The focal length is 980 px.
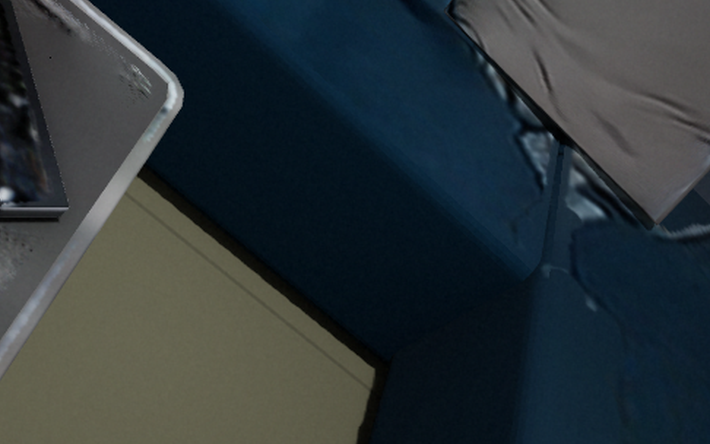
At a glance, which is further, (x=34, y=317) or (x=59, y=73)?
(x=59, y=73)

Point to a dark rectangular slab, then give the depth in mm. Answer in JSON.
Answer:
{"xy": [19, 120], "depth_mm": 586}

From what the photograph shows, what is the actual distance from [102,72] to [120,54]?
2.7 centimetres

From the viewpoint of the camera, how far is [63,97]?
641 millimetres

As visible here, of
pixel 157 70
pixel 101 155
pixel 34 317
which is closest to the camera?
pixel 34 317

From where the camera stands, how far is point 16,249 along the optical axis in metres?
0.562

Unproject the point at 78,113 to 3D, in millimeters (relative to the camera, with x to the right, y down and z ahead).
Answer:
(-184, -72, 643)

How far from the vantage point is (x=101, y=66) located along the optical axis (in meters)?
0.678

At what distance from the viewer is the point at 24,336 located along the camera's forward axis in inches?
21.09

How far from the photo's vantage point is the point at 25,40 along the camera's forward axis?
64.2cm

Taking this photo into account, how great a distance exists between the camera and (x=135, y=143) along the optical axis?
664 mm

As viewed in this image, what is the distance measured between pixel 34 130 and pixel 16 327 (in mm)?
126

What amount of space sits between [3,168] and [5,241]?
4.2 cm

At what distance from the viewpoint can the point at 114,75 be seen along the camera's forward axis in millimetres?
683

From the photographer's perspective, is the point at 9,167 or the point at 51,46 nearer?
the point at 9,167

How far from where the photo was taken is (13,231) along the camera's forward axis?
0.566 m

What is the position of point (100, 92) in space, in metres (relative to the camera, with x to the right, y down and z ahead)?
(-0.175, -0.089, 0.665)

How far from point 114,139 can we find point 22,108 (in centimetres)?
7.6
